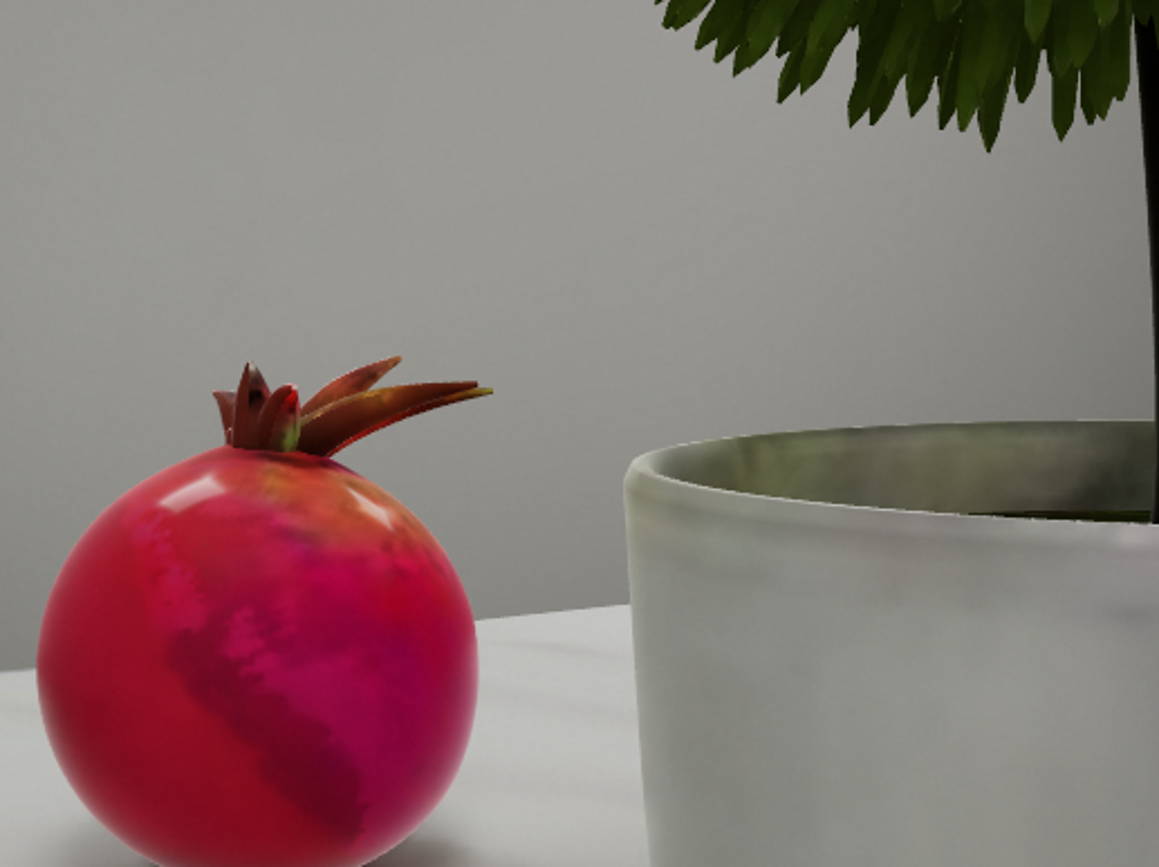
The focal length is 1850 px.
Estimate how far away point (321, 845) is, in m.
0.292
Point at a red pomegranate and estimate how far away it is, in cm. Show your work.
Pixel: (220, 673)
Edge pixels: (45, 610), (475, 629)
Size in the image = √((475 − 45)² + (629 − 610)²) = 430 px
Real size ≈ 6.9 cm
Depth = focal length × real size ÷ size in the image = 1850 × 6.9 ÷ 430 = 29.7 cm
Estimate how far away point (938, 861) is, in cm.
12.5
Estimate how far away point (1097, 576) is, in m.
0.116
